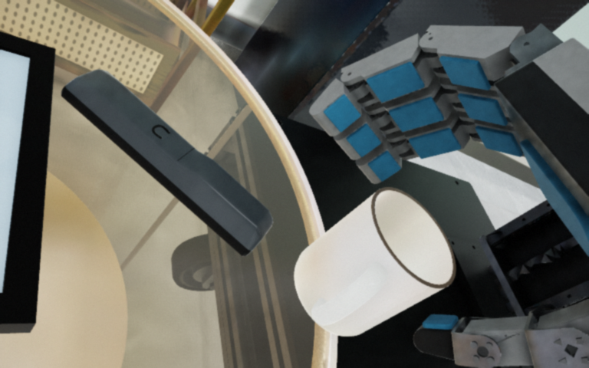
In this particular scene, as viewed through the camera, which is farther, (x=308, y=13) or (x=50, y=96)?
(x=308, y=13)

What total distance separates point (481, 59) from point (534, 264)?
50.1 cm

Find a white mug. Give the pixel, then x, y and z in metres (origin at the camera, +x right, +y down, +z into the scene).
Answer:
(337, 284), at (0.029, 0.069, 0.309)

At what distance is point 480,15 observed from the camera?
35.13 inches

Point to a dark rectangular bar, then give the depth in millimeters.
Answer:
[133, 122], 321 millimeters

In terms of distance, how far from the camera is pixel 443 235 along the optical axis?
332 millimetres

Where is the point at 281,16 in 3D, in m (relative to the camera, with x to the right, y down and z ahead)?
(-0.034, -0.426, 1.138)

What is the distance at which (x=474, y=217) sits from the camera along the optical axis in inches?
33.65

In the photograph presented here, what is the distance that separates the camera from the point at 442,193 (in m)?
0.831

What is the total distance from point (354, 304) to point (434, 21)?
76.2 cm

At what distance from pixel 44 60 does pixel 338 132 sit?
210mm

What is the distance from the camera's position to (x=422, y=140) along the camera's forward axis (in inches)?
12.88

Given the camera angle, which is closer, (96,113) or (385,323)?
(96,113)

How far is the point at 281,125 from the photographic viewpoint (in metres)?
0.643

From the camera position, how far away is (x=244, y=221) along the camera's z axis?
324 mm

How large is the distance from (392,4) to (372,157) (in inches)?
23.27

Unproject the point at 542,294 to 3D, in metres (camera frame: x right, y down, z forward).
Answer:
(0.362, 0.161, 0.652)

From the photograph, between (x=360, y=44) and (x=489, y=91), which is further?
(x=360, y=44)

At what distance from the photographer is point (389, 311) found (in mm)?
308
